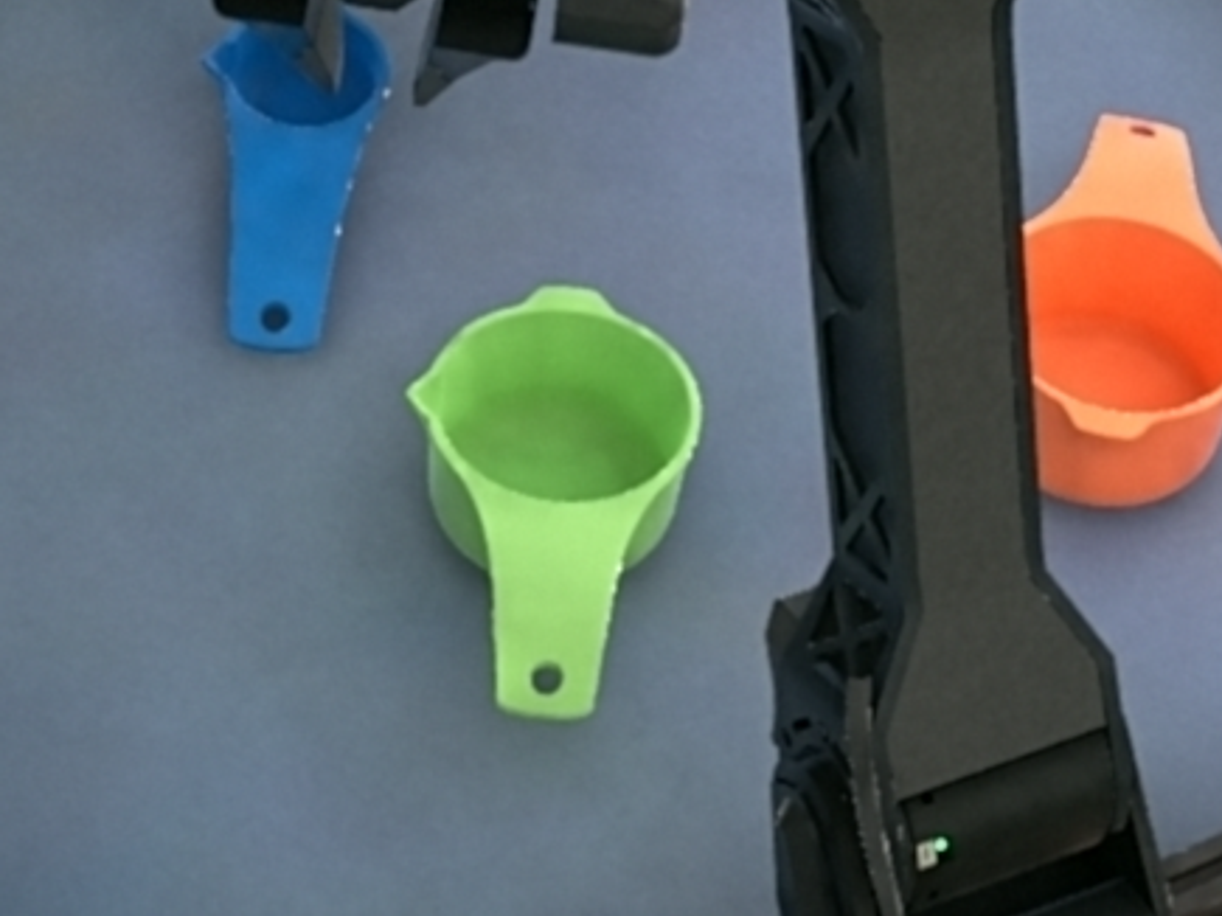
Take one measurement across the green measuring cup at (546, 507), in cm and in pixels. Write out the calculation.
Real size ≈ 7.6 cm
Endpoints: (449, 538), (688, 462)
Size in the image = √((688 − 449)² + (538 − 462)²) = 251 px
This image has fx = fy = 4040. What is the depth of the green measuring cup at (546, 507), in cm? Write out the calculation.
Depth = focal length × real size / size in the image = 4040 × 7.6 / 251 = 122.3 cm
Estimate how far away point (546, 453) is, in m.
1.225
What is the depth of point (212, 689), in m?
1.151
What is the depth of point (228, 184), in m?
1.283
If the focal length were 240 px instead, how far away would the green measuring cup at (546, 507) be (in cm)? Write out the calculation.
Depth = focal length × real size / size in the image = 240 × 7.6 / 251 = 7.3 cm
